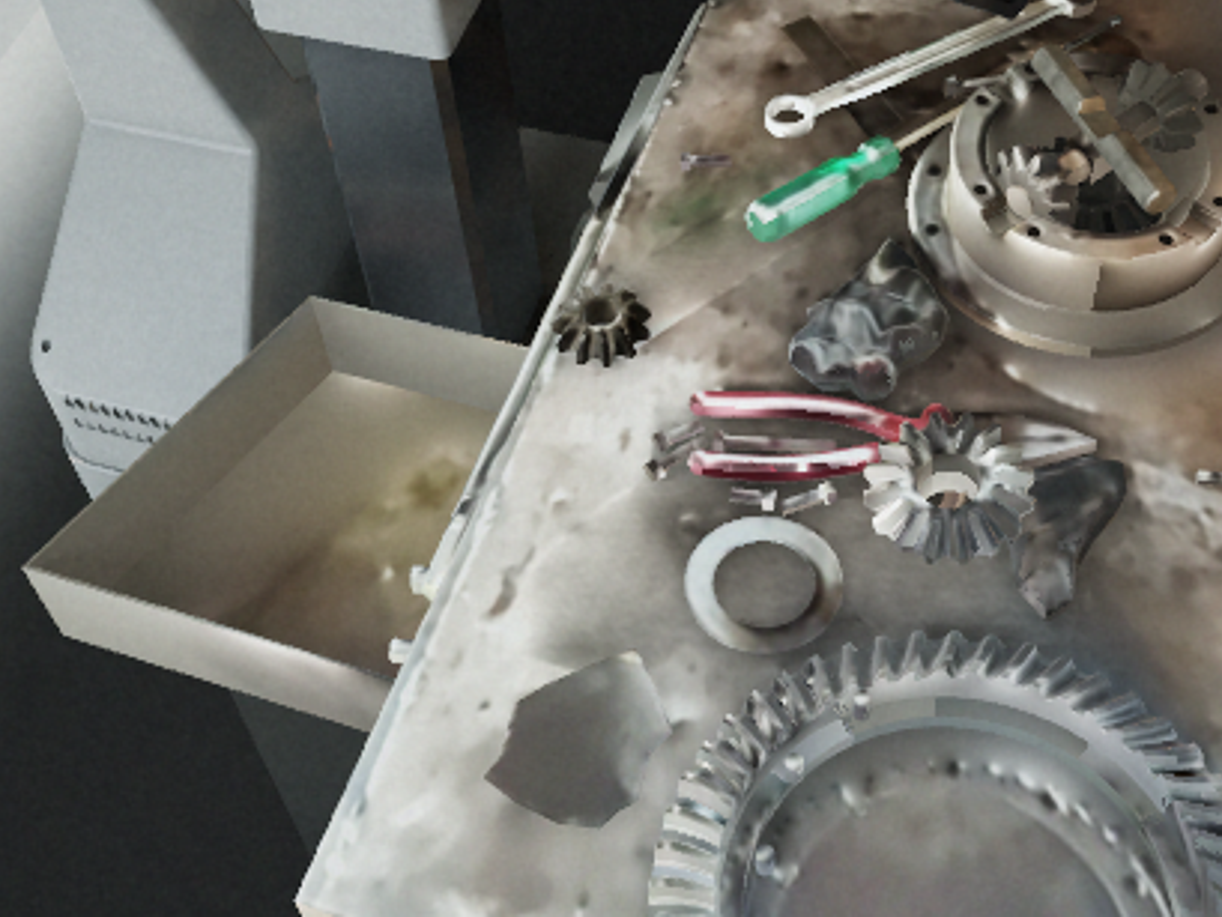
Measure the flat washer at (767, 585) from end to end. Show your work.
Physical span ≈ 8.5 cm
Endpoints: (684, 585), (842, 585)
Span in the image = 842 - 684 = 158 px
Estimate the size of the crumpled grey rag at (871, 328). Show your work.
Physical span ≈ 9.4 cm
Endpoints: (812, 383), (925, 279)
Span in the image = sqrt((925 - 812)^2 + (383 - 279)^2) = 154 px
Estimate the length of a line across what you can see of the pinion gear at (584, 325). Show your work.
Physical span ≈ 5.7 cm
Endpoints: (550, 325), (645, 325)
Span in the image = 645 - 550 = 95 px
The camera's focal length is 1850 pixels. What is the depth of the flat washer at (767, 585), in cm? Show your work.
Distance from the camera = focal length * physical span / span in the image = 1850 * 8.5 / 158 = 99.5 cm
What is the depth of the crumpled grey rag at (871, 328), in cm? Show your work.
Distance from the camera = focal length * physical span / span in the image = 1850 * 9.4 / 154 = 112.9 cm
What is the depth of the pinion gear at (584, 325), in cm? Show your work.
Distance from the camera = focal length * physical span / span in the image = 1850 * 5.7 / 95 = 111.0 cm
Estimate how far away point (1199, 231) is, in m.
1.045
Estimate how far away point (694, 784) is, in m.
0.900
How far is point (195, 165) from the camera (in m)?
1.568
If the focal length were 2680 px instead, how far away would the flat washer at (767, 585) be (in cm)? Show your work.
Distance from the camera = focal length * physical span / span in the image = 2680 * 8.5 / 158 = 144.2 cm
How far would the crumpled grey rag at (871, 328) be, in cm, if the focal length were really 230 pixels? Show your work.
Distance from the camera = focal length * physical span / span in the image = 230 * 9.4 / 154 = 14.0 cm
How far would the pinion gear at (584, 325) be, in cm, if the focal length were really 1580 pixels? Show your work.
Distance from the camera = focal length * physical span / span in the image = 1580 * 5.7 / 95 = 94.8 cm
